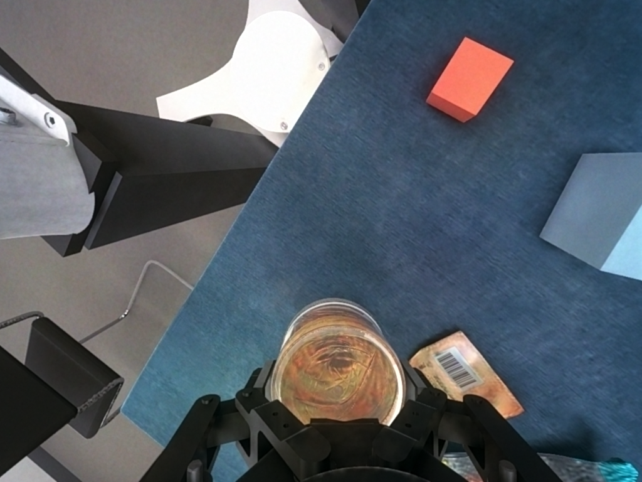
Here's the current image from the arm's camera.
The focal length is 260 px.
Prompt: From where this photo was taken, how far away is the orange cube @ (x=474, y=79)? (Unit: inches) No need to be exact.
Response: Approximately 7in.

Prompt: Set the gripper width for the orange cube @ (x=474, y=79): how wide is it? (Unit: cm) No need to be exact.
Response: Approximately 3cm.

